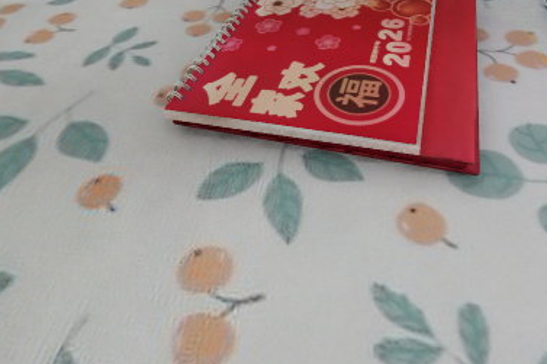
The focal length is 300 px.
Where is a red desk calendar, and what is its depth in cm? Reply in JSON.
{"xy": [356, 84], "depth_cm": 16.7}
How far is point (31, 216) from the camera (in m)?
0.151
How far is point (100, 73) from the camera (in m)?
0.216
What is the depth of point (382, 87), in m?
0.164
